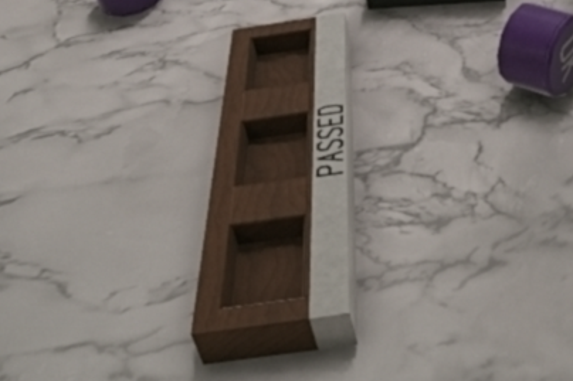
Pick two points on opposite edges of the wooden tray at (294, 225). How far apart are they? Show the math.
True size ≈ 7.1 cm
Edge pixels: (210, 190), (354, 187)
Size in the image = √((354 - 210)² + (190 - 187)²) = 144 px
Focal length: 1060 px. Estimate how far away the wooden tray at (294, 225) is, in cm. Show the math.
Depth = focal length · true size / size in the image = 1060 · 7.1 / 144 = 52.3 cm
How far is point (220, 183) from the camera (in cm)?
51.8
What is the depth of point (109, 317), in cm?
48.8
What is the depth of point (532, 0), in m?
0.64
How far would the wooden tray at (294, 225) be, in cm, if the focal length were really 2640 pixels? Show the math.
Depth = focal length · true size / size in the image = 2640 · 7.1 / 144 = 130.2 cm
